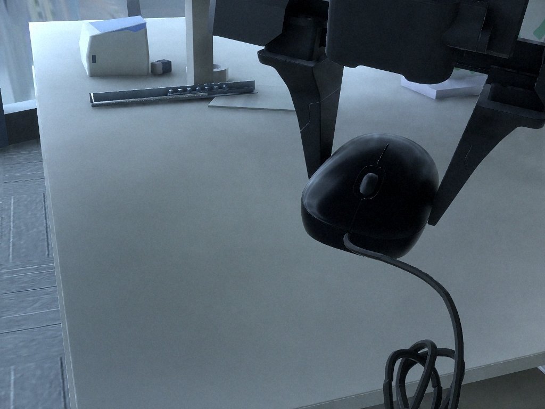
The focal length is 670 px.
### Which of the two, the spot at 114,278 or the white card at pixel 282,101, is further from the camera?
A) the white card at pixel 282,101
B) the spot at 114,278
A

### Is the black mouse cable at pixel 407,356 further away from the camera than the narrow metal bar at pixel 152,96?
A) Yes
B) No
B

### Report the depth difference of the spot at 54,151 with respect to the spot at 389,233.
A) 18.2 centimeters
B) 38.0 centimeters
B

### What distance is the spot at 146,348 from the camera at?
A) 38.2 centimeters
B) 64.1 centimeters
A

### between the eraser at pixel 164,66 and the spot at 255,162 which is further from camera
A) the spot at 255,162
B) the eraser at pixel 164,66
B

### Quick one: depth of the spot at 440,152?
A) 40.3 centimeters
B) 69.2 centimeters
B

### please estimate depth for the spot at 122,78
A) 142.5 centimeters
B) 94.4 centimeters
B

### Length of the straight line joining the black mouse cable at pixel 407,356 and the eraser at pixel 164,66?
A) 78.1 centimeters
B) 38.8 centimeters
A

